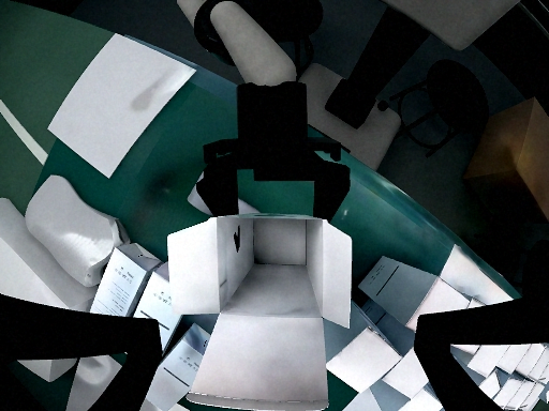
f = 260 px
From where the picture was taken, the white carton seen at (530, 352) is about 242 mm away.
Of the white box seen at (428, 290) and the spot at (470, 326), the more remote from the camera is the white box seen at (428, 290).
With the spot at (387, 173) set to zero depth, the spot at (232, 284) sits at -960 mm.
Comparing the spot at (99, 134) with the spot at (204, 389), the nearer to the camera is the spot at (204, 389).
